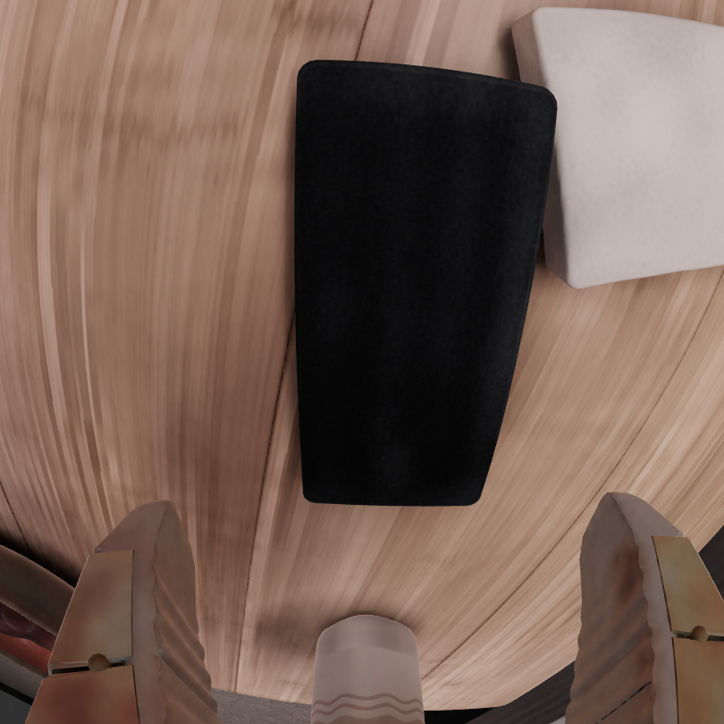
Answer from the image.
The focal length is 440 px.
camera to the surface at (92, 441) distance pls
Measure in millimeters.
~165 millimeters
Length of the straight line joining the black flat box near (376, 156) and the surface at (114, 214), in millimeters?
~87 millimeters
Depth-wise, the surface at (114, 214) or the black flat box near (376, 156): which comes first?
the black flat box near (376, 156)
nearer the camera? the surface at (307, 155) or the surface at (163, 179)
the surface at (307, 155)
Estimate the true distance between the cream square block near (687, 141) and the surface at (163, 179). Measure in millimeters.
~154 millimeters
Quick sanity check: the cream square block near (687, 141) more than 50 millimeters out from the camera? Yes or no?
yes
